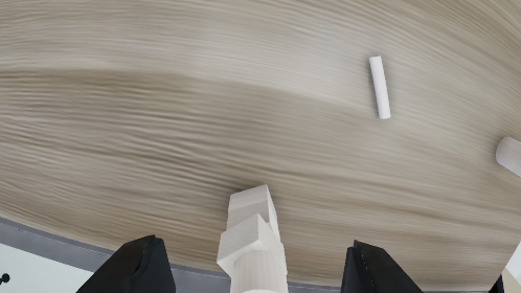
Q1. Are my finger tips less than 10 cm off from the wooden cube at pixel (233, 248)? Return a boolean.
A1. True

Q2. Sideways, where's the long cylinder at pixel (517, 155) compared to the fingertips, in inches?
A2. 9.2 in right, roughly.

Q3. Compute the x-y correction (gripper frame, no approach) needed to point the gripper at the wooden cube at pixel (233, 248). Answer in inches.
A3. Move the gripper 0.6 in left and 1.4 in down.

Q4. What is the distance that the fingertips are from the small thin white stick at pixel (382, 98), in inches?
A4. It's 6.7 in.

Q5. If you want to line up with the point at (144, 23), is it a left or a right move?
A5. Should be left.

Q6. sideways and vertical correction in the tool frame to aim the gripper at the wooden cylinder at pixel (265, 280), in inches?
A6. It's 0.1 in right and 1.4 in down.

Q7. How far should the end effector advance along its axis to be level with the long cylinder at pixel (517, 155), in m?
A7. Looks like 0.125 m.

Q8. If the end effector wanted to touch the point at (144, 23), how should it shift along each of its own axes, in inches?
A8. In the gripper's frame, the offset from the fingertips to the point at (144, 23) is 3.3 in left, 3.7 in up and 5.6 in forward.

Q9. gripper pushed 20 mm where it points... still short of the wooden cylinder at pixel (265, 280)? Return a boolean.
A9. True

